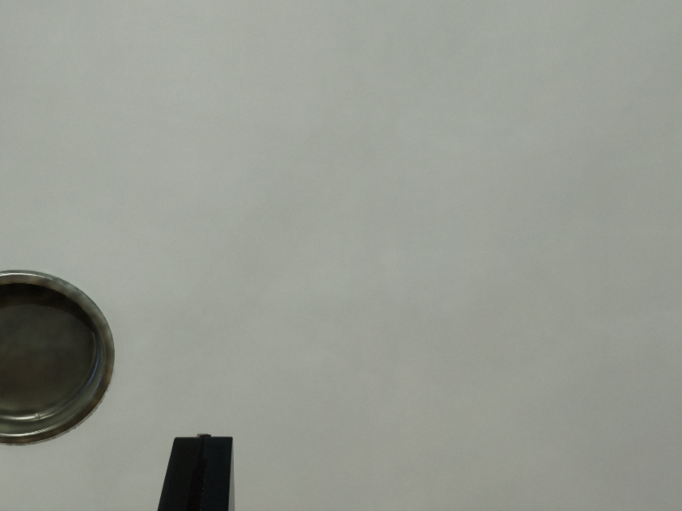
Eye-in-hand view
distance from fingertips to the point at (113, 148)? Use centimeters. about 11.9 cm
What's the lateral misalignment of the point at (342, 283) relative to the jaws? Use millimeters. right by 41 mm
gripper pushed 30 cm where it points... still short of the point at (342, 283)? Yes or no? no
